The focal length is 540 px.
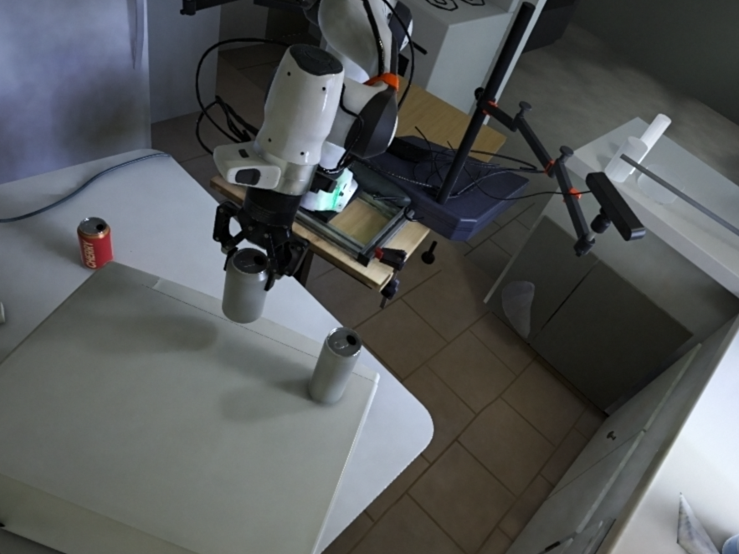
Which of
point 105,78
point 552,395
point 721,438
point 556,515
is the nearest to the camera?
point 721,438

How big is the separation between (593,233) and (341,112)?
0.581 meters

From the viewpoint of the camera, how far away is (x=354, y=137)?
749mm

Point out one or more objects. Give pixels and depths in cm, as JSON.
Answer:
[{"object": "white microwave", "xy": [65, 443], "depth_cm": 76.8}, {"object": "tall silver soda can", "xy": [327, 377], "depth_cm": 83.8}]

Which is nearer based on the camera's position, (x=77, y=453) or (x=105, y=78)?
(x=77, y=453)

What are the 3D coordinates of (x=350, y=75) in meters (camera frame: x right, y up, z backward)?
(-0.042, 0.465, -1.249)

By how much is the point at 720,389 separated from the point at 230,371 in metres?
1.216

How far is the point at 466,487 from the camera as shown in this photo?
2004 mm

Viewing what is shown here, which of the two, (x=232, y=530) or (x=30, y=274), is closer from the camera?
(x=232, y=530)

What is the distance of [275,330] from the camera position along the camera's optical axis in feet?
3.204

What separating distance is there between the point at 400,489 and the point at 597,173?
4.523 feet

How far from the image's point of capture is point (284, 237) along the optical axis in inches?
30.98

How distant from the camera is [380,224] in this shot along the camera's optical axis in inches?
67.24

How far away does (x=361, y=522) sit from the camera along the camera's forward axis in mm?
1831

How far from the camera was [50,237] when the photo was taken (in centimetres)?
136.2

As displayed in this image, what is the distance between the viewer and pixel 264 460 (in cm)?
81.5

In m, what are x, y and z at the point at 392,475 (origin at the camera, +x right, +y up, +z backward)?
(0.054, -0.436, -1.174)

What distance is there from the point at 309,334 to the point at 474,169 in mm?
900
